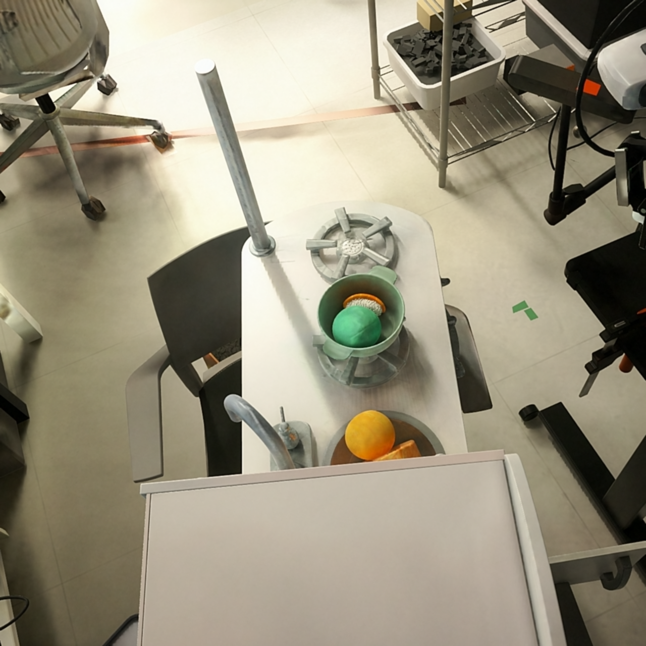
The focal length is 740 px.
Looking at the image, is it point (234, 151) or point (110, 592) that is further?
point (110, 592)

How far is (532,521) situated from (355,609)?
0.460ft

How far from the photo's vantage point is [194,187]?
2.47 m

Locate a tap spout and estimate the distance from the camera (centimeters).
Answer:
[262,429], 85.2 centimeters

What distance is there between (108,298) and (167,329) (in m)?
1.02

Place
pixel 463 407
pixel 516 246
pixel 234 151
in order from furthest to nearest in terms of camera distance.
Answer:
pixel 516 246 → pixel 463 407 → pixel 234 151

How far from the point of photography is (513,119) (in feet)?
8.11

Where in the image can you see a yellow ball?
[378, 434]

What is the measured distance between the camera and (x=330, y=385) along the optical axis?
1042 millimetres

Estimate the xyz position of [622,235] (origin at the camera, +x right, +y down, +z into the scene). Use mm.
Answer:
(881, -258, 2183)

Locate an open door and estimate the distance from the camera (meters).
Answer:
(602,563), 1.026 meters

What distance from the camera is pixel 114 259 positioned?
2349mm

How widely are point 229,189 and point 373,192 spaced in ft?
1.56

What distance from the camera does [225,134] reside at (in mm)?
951

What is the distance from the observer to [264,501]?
57.6cm

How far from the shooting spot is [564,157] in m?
1.11

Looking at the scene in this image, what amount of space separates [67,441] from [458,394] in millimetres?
1370

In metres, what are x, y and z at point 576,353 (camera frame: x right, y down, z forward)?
(0.683, 0.081, 2.001)

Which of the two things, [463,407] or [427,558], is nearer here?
[427,558]

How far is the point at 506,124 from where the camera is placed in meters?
2.46

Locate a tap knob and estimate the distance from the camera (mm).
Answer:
(291, 436), 961 mm
